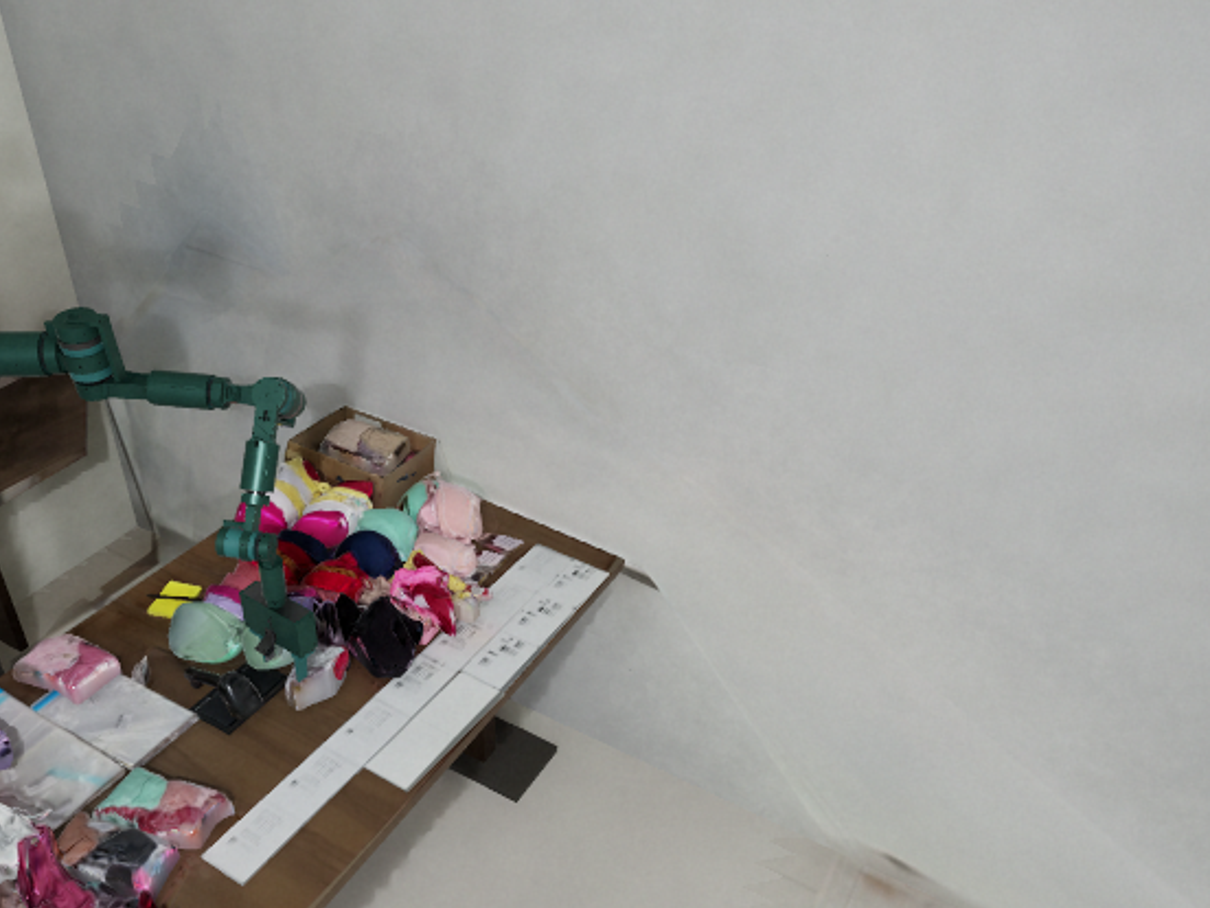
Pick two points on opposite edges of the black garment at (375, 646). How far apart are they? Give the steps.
Physical size ≈ 16.3 cm
Opposite edges: (373, 675), (381, 596)
Apparent size = sqrt((381 - 373)^2 + (675 - 596)^2) = 79 px
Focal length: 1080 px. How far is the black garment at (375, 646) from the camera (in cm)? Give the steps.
Depth = focal length * physical size / apparent size = 1080 * 16.3 / 79 = 222.8 cm
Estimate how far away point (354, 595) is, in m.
2.36
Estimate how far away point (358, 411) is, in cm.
286.0
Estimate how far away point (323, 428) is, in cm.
282.4
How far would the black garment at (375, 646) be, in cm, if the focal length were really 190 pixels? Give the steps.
Depth = focal length * physical size / apparent size = 190 * 16.3 / 79 = 39.2 cm
